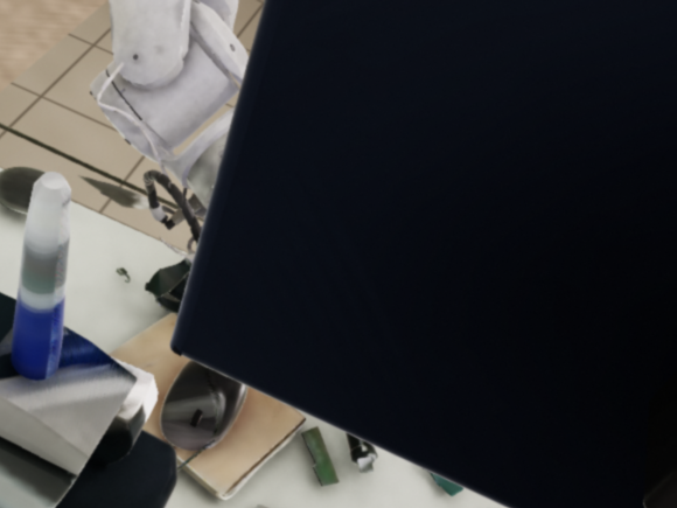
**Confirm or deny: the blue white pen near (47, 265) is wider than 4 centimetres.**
No.

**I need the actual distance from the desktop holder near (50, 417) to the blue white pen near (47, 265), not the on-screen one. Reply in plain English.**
roughly 8.2 centimetres

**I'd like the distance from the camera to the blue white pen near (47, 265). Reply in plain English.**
Its depth is about 36.8 centimetres.

